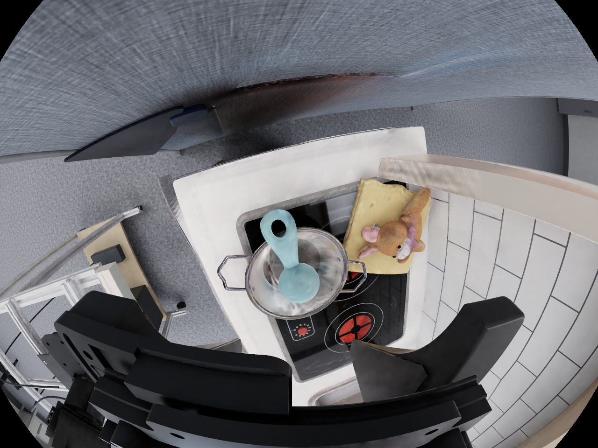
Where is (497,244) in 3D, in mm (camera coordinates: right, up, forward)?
(201, -21, 177)

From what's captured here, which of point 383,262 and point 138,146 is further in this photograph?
point 138,146

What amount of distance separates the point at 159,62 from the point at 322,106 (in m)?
0.522

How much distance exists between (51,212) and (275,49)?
1.147 metres

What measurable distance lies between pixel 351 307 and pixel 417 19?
30.3 cm

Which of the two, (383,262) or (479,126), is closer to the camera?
(383,262)

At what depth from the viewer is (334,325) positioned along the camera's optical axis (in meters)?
0.282

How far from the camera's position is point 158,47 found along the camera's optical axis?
3.34 inches

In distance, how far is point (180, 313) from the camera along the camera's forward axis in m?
0.825

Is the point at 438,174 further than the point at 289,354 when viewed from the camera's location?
No

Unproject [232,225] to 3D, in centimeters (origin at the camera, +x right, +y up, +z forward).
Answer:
(-6.2, -0.2, 21.4)

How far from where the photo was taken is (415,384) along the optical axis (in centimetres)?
6.2

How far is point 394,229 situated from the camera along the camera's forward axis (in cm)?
22.8

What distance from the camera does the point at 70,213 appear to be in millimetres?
640

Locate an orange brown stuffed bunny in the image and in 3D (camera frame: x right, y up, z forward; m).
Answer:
(403, 235), at (0.108, -0.012, 0.225)

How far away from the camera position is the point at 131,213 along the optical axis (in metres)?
0.671

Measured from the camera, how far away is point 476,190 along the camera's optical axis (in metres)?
0.123

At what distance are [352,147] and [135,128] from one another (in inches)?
9.61
